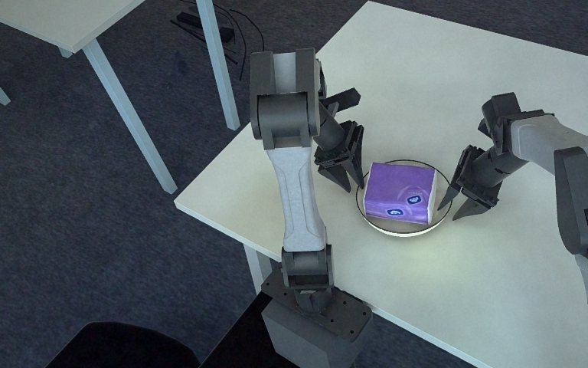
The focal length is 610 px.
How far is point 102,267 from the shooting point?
2.16 m

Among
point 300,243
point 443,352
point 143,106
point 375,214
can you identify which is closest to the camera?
point 300,243

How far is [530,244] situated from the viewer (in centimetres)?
108.3

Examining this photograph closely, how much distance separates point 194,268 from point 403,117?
105.7 centimetres

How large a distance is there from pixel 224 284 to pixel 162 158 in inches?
27.47

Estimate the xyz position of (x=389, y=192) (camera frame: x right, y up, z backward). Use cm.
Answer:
(17.7, -1.5, -112.5)

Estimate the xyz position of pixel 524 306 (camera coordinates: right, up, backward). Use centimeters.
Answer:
(38.4, -20.4, -100.9)

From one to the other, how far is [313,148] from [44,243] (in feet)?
4.61

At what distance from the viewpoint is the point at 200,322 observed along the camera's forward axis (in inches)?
77.13

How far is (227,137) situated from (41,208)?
30.91 inches

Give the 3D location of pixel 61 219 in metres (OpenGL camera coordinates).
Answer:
(-0.899, -0.138, -2.342)

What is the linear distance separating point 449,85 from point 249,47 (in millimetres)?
1664

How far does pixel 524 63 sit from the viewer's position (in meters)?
1.40

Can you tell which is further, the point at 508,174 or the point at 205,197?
the point at 205,197

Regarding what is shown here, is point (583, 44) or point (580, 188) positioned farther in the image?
point (583, 44)

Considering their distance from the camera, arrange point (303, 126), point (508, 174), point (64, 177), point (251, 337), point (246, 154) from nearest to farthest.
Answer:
point (303, 126), point (508, 174), point (251, 337), point (246, 154), point (64, 177)

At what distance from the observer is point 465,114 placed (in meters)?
1.32

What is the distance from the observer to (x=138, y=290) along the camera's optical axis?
207.4cm

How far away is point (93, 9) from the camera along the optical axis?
1832 millimetres

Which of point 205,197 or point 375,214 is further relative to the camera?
point 205,197

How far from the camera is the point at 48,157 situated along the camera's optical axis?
258.8 cm

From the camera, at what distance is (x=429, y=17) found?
5.129 ft

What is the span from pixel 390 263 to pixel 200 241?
1189mm
